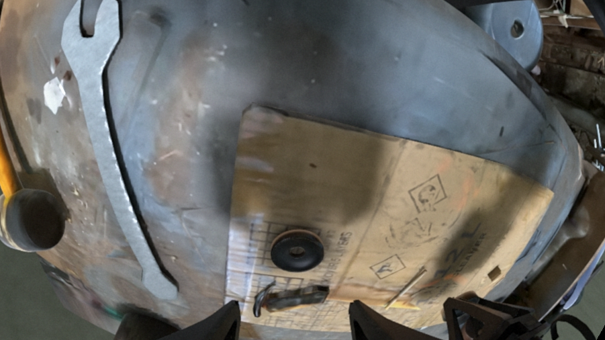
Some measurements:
(1) Gripper vs the black rubber mallet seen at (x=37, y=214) in the camera picture: move up or move down to point straight at it?
Solution: up
(2) Please report the distance between the fingertips and the steel open-end wrench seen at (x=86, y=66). (in cm) A rough figure will do.
Solution: 21
(3) How far does the hand need to go straight ahead to be even with the black rubber mallet? (in cm) A rough figure will do.
Solution: 1
